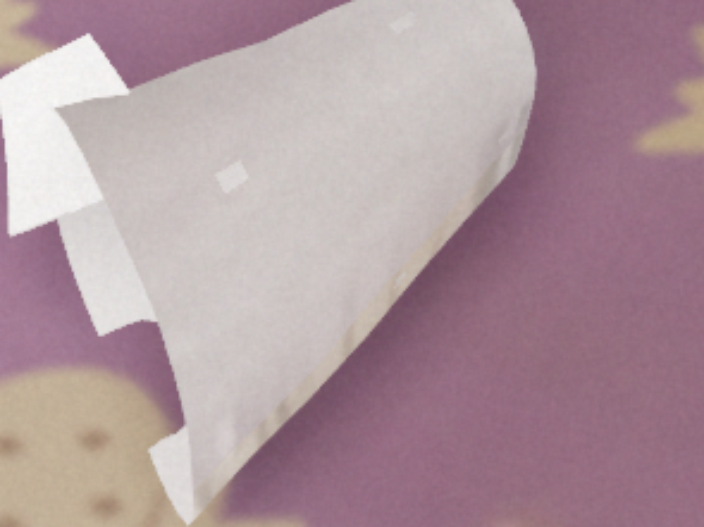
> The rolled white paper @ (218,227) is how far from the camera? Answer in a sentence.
I'd estimate 18.8 cm.
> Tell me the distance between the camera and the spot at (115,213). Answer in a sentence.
It's roughly 18.7 cm from the lens.
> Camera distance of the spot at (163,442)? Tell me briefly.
21.1 cm from the camera.
